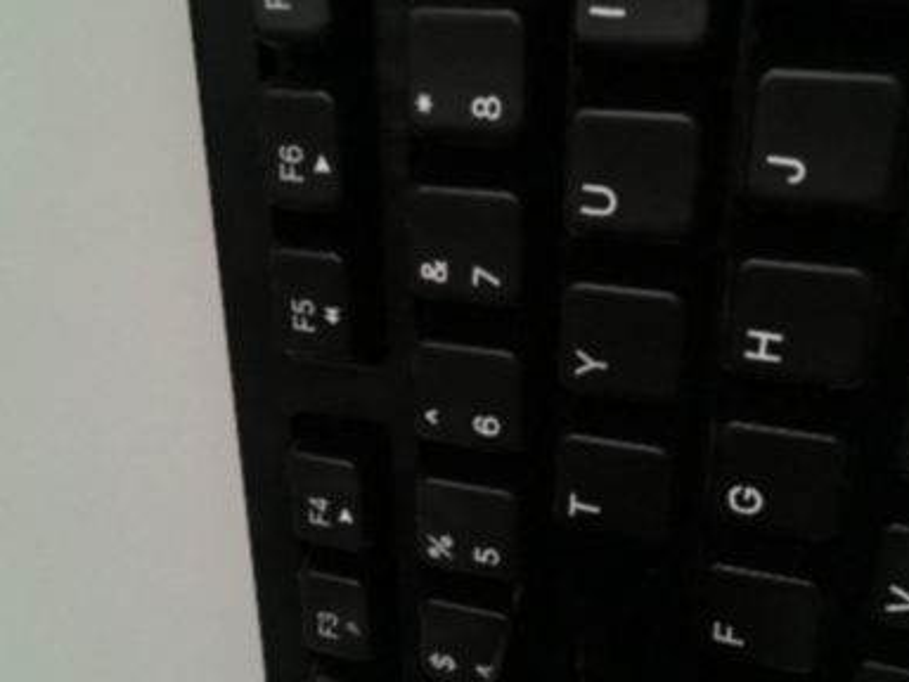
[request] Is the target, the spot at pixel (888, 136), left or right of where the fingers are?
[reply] right
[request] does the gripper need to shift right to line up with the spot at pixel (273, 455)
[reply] no
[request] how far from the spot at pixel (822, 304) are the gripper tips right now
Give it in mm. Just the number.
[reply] 51
